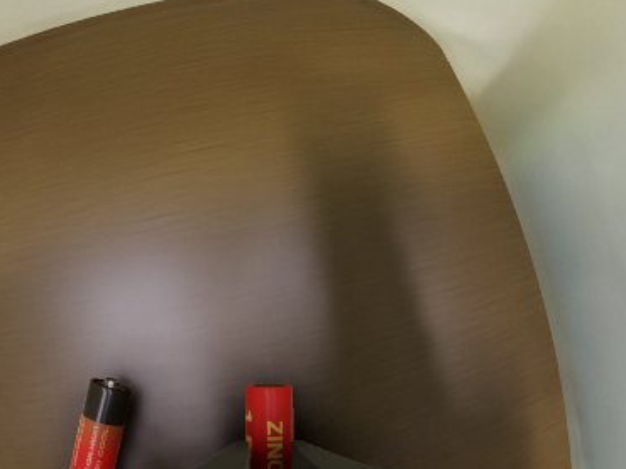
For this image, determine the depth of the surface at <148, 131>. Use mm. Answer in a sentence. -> It's about 104 millimetres away.
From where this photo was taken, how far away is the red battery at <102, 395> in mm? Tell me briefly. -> Somewhere near 74 millimetres.
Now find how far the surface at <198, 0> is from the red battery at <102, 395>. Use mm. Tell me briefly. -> Best guess: 125 millimetres.
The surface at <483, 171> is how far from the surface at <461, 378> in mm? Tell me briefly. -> Best guess: 61 millimetres.
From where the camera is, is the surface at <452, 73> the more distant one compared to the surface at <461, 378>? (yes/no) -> yes
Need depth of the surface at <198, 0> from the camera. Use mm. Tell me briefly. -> Around 121 millimetres.
